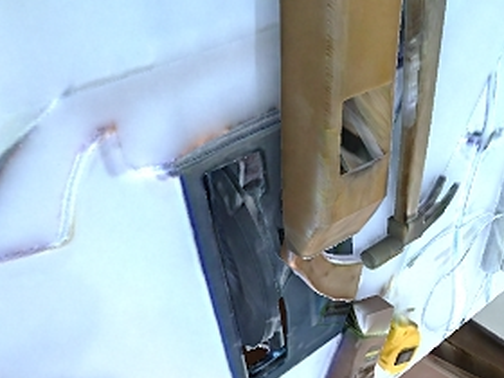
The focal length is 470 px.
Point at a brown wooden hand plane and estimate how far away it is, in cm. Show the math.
Pixel: (346, 135)
Edge pixels: (280, 80), (395, 80)
Size in pixels = 395 - 280 = 115 px
Real size ≈ 6.9 cm
Depth = focal length · real size / size in pixels = 470 · 6.9 / 115 = 28.2 cm
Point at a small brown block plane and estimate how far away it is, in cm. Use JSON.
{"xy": [357, 375], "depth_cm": 46.5}
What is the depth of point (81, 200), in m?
0.256
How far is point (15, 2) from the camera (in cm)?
20.2
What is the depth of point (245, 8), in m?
0.266
